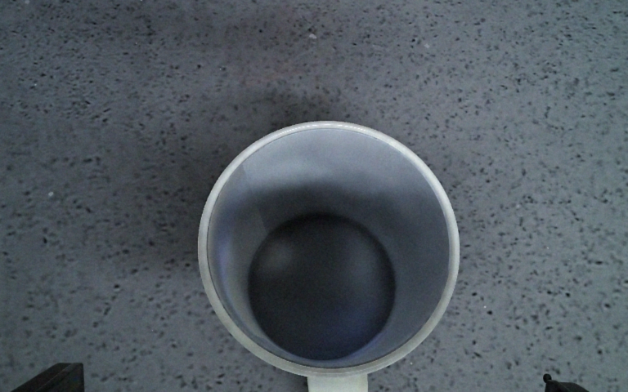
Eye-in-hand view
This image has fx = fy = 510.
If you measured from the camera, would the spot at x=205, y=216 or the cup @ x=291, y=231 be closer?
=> The spot at x=205, y=216
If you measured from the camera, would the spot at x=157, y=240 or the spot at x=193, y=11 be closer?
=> The spot at x=157, y=240
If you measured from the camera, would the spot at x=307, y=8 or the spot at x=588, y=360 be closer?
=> The spot at x=588, y=360
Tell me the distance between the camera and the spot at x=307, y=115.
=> About 0.280 metres
